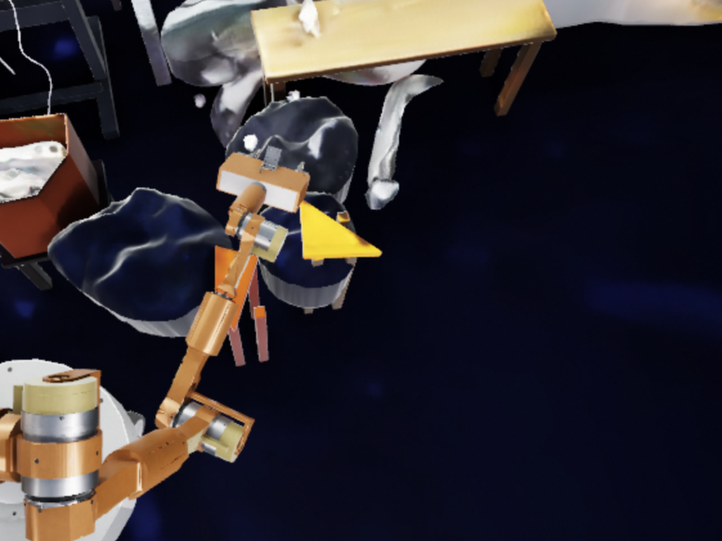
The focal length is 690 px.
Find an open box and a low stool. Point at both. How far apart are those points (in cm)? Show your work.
Open box: pixel (37, 229), depth ~ 179.9 cm
Low stool: pixel (26, 262), depth ~ 191.9 cm
Difference across the image ~ 11.3 cm
Depth difference = 191.9 - 179.9 = 12.0 cm
Straight-line distance = sqrt(difference across the image**2 + depth difference**2) = sqrt(11.3**2 + 12.0**2) = 16.5 cm
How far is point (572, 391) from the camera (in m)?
2.10
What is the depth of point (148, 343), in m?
2.12
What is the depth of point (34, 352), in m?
2.10
